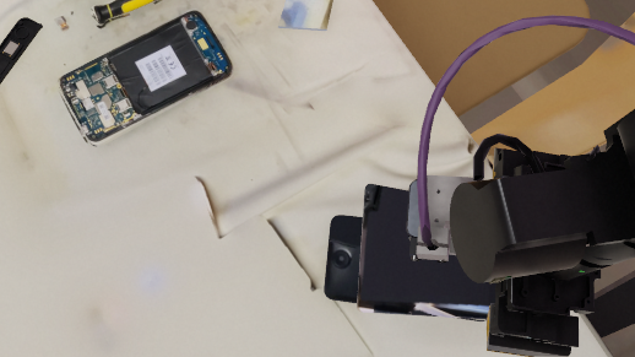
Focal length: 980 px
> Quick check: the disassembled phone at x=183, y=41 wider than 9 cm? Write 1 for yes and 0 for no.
0
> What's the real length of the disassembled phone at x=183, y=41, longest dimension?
about 14 cm
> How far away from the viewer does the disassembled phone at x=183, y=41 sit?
about 86 cm
